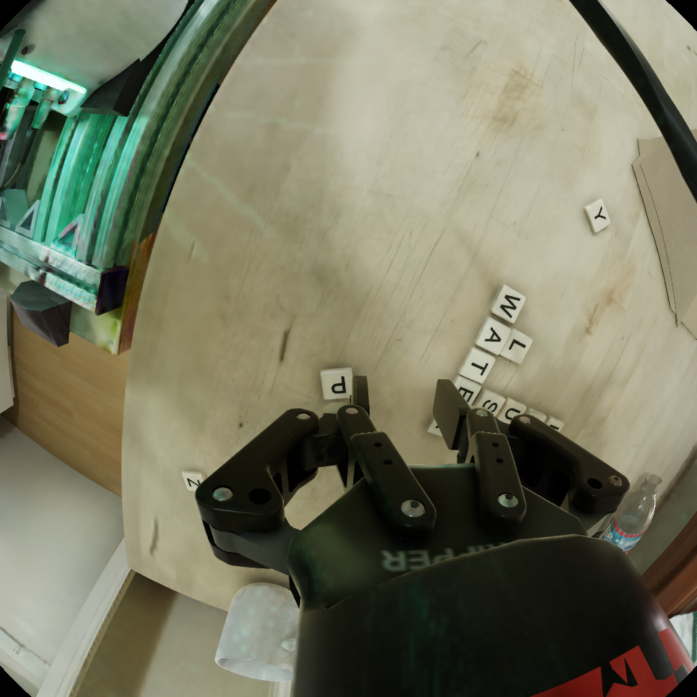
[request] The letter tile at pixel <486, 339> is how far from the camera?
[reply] 7.4 inches.
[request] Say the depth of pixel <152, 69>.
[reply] 6.2 inches.
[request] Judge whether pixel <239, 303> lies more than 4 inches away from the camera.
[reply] Yes.
